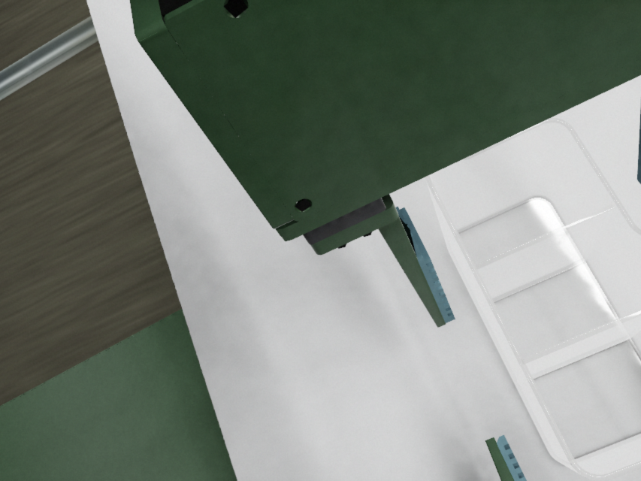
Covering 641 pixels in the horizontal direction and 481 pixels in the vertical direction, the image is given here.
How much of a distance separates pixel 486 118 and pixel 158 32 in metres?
0.080

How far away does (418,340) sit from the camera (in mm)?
329

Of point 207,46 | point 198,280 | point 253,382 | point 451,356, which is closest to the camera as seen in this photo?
point 207,46

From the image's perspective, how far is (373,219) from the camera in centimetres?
17.5

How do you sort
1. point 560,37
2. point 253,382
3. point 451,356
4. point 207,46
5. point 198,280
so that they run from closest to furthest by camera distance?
point 207,46 → point 560,37 → point 451,356 → point 253,382 → point 198,280

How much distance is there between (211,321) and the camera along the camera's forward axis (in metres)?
0.362

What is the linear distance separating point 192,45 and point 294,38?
0.020 m

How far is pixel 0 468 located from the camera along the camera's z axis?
2.772 feet

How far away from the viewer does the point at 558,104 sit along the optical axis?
158 millimetres

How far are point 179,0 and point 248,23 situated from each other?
13 millimetres

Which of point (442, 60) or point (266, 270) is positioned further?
point (266, 270)

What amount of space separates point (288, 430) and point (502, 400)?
0.360ft

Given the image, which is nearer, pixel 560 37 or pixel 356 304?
pixel 560 37

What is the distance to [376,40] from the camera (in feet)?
0.426

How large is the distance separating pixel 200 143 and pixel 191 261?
0.254 ft

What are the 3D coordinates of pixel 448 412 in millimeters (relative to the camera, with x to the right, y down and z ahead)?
(63, 85, 315)

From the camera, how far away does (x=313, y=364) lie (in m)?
0.339

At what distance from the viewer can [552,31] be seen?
0.140 m

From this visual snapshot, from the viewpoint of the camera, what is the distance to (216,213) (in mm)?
381

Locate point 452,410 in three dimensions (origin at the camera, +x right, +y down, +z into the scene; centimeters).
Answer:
(6.5, 8.4, 31.5)

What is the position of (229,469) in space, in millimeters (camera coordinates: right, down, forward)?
(-110, 277, 767)

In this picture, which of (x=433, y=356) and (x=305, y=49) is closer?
(x=305, y=49)

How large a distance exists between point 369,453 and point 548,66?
0.227 meters
